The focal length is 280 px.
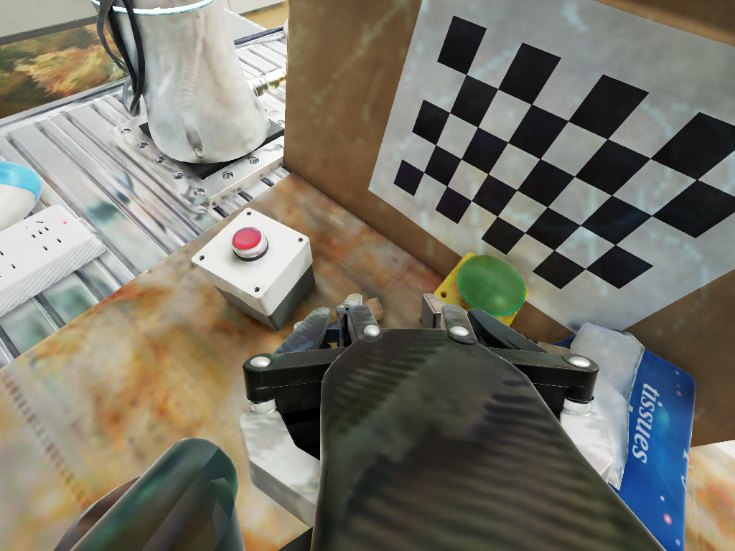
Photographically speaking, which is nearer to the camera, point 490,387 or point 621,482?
point 490,387

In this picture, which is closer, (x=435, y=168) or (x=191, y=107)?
(x=435, y=168)

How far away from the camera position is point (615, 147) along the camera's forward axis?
0.20 m

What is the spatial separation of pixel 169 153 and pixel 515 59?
41.5cm

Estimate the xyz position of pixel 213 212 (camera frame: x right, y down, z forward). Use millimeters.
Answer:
(-206, -84, 370)

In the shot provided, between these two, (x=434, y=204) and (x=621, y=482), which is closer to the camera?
(x=621, y=482)

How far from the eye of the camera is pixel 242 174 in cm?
38.7

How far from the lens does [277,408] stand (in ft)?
0.30

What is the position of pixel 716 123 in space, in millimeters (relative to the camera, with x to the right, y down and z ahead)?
(210, -92, 166)

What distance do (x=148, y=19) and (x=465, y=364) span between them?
405 mm

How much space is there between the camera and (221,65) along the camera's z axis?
32.5 centimetres

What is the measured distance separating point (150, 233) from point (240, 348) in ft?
0.69

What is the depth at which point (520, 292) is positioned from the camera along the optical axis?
0.777ft

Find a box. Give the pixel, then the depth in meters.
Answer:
(237, 260), 0.238 meters

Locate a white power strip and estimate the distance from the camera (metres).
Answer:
(46, 255), 0.287 metres

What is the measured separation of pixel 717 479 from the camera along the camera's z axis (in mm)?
258

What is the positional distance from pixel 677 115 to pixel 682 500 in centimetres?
24.6

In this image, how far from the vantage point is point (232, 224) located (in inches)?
10.13

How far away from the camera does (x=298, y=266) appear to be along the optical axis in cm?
26.1
